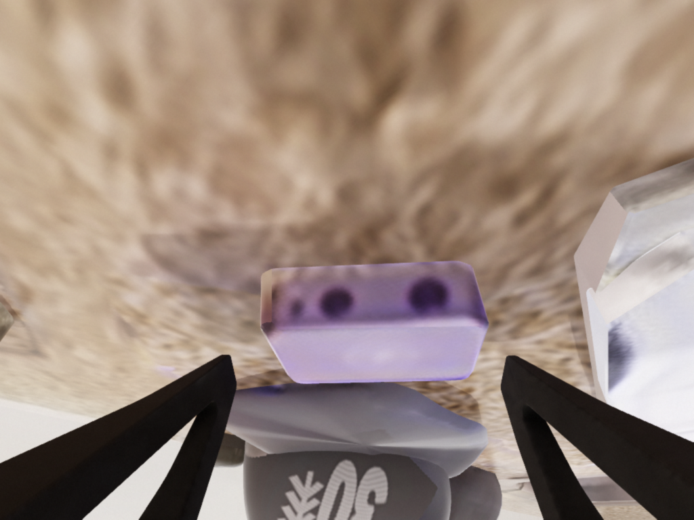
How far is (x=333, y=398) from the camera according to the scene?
17.5 cm

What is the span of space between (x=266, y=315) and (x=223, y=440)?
0.260m

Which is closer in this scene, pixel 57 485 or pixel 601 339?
pixel 57 485

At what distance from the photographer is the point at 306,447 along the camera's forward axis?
0.242m

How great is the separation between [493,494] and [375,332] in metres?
0.457

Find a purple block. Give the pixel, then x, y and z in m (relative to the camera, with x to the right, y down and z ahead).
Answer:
(389, 337), at (0.013, 0.024, 0.104)

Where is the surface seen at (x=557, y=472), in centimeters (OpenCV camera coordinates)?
(5.4, 5.4, 8.5)

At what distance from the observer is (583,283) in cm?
10.8

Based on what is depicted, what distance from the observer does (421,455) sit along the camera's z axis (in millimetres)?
255

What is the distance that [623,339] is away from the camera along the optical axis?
98 millimetres

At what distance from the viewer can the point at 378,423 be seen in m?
0.192

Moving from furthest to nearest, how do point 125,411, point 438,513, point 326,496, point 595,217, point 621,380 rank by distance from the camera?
point 438,513 > point 326,496 > point 621,380 > point 595,217 > point 125,411

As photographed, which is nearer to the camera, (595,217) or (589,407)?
(589,407)

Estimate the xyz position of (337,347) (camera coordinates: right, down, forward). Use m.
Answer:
(-0.003, 0.028, 0.109)

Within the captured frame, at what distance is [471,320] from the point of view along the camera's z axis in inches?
3.85

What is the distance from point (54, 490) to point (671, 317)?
13.8 centimetres

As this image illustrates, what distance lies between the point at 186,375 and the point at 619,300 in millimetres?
120

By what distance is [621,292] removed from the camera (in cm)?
9.1
